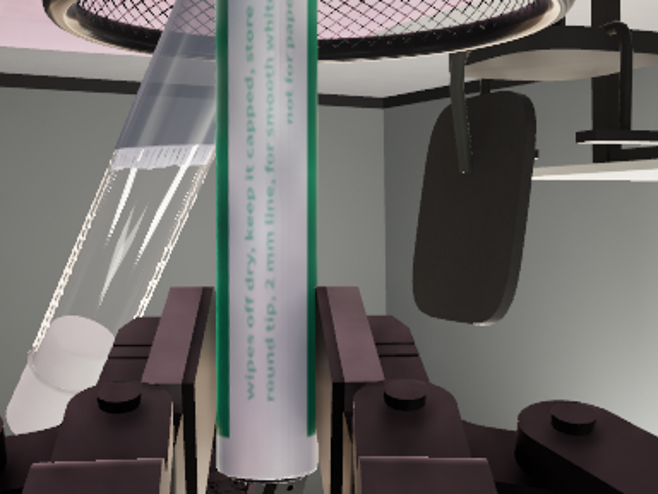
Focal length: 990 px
Out of the spot at x=345, y=472 and the spot at x=384, y=52, which is closer in?
The spot at x=345, y=472

Can you tell how far the black mesh holder at x=458, y=35 is from the camera? I need it in cm. Roughly is fine.
Roughly 20 cm

dist the black mesh holder at x=458, y=35 to the spot at x=384, y=52? I need it in cm. Roughly is fine.
Roughly 2 cm

What depth does the camera see the spot at x=105, y=35 at? I need it in cm. Roughly is fine.
Roughly 19 cm

